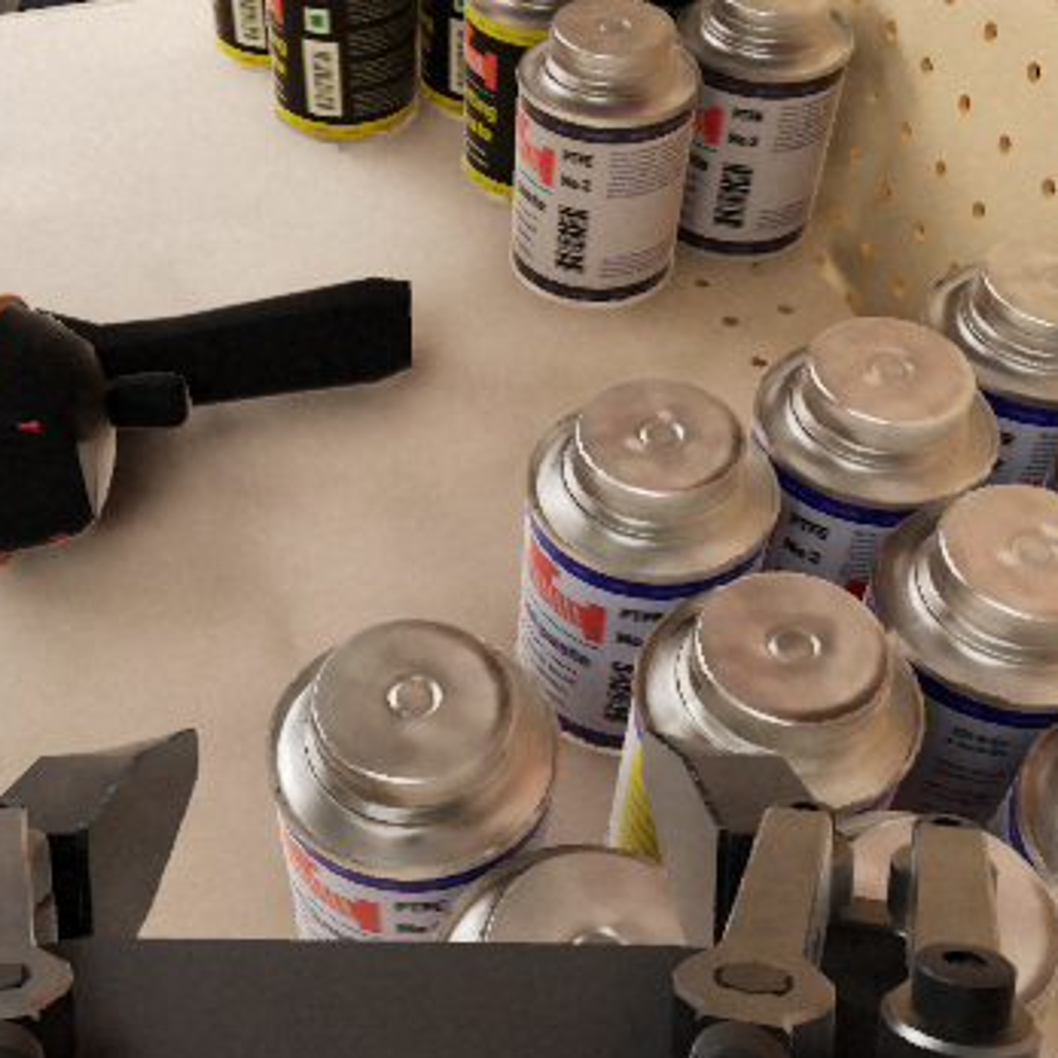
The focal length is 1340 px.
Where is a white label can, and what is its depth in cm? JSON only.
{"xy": [586, 123], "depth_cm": 46.7}
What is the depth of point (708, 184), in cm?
52.5
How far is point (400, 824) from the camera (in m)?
0.28
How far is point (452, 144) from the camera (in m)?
0.60
